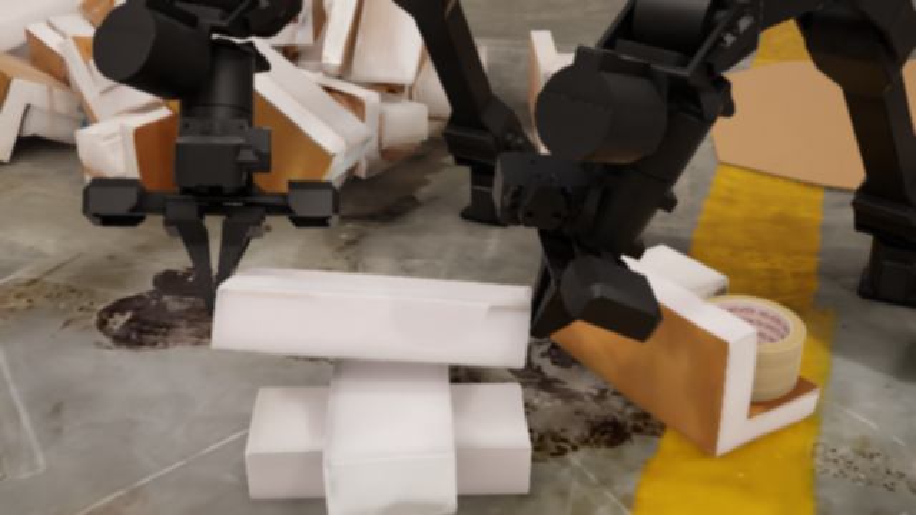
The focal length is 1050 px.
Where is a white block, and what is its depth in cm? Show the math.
Pixel: (487, 309)
Edges: (214, 308), (529, 327)
Size in the image = sqrt((529 - 214)^2 + (327 - 308)^2) = 316 px
Actual size ≈ 22.7 cm
Depth = focal length * actual size / size in the image = 1050 * 22.7 / 316 = 75.4 cm
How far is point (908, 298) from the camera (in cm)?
108.0
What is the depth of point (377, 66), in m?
1.400
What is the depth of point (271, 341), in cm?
75.9
